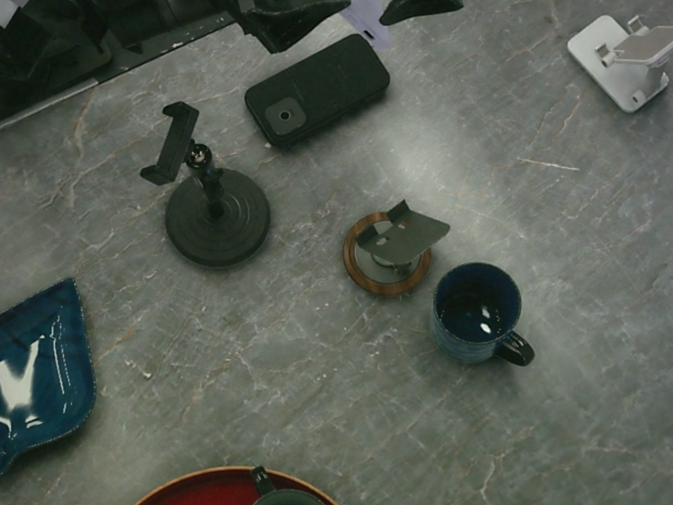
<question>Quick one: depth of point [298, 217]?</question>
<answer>It's about 1.63 m away.</answer>
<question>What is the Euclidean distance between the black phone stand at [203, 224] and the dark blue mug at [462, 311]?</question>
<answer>I get 0.29 m.</answer>
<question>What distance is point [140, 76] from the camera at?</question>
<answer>Looks like 1.67 m.</answer>
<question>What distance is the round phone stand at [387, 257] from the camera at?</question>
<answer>It's about 1.50 m away.</answer>
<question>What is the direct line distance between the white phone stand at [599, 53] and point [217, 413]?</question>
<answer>Estimated: 0.57 m.</answer>
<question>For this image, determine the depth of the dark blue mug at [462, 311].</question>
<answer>The depth is 1.59 m.</answer>
